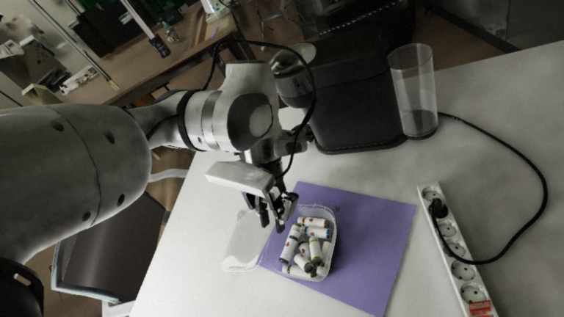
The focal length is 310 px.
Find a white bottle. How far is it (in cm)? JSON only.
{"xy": [293, 243], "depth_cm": 72.1}
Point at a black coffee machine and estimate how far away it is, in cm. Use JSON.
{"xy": [356, 103], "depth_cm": 74.6}
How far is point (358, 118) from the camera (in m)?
0.78
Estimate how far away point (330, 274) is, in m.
0.68
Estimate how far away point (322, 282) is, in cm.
67.9
